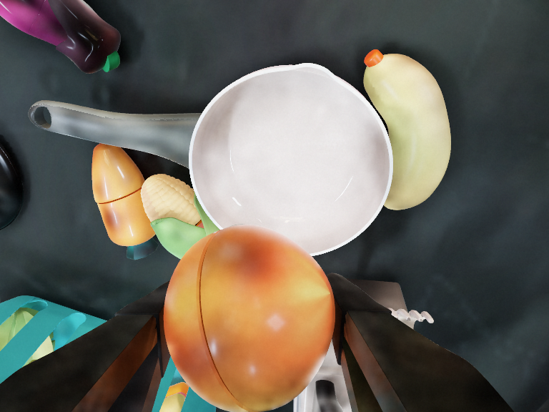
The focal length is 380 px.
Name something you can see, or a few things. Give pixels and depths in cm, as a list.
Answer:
- frying pan (316, 177): 24.3 cm
- orange fruit (257, 302): 10.1 cm
- pale yellow toy (416, 109): 19.1 cm

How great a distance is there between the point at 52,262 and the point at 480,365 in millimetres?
363

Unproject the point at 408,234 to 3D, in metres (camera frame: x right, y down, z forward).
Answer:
(0.093, 0.020, 0.263)

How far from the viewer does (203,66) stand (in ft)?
0.726

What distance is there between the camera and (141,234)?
0.245 meters

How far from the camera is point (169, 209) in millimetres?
228

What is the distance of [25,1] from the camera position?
0.608 feet

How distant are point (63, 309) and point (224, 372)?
10.75 inches

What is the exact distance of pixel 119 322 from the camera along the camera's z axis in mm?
108

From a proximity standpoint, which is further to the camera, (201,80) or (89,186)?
(89,186)

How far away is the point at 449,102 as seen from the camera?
21.9 cm

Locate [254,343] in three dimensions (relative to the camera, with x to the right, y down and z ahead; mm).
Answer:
(-5, 36, 98)

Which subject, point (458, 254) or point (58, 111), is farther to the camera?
point (458, 254)

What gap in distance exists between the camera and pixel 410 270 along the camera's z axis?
0.911ft

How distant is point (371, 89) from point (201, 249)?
0.134 meters

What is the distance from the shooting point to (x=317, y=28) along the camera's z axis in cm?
20.7

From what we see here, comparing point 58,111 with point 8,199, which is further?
point 8,199

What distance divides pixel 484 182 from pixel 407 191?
66 millimetres
